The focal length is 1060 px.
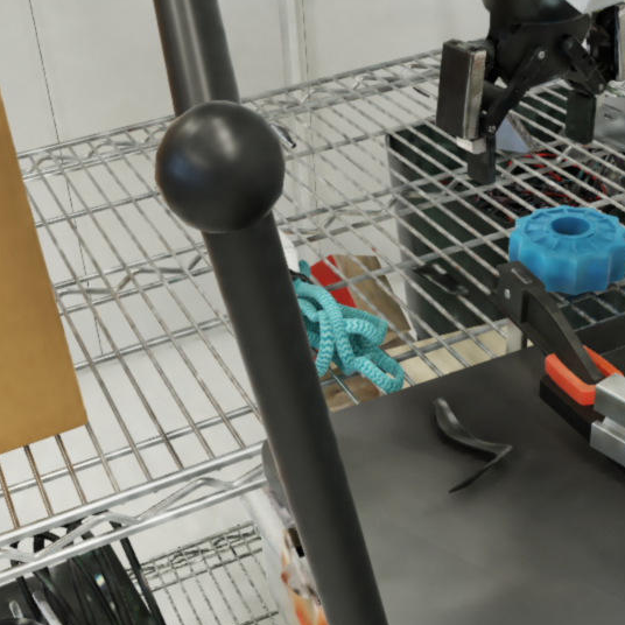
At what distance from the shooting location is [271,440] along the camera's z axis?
1.131ft

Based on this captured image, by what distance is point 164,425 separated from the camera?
5.819ft

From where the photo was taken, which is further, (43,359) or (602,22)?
(602,22)

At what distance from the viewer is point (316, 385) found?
336 millimetres

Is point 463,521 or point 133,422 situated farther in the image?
point 133,422

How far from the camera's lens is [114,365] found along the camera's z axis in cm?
192.7

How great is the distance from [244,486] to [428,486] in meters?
0.139

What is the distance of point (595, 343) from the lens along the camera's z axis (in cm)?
64.5

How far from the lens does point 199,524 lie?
157.3 cm

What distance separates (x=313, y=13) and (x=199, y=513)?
0.849m

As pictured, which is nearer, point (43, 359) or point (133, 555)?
point (43, 359)

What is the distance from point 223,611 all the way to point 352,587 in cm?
110.8

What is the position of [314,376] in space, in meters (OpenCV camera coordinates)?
(0.000, 0.020, 0.334)

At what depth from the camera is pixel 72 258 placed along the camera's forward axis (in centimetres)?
182.8

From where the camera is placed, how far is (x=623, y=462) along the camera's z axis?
0.533 meters

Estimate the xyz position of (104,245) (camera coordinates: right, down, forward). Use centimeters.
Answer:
(-36.6, -11.8, 184.5)

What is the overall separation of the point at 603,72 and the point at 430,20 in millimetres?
1165
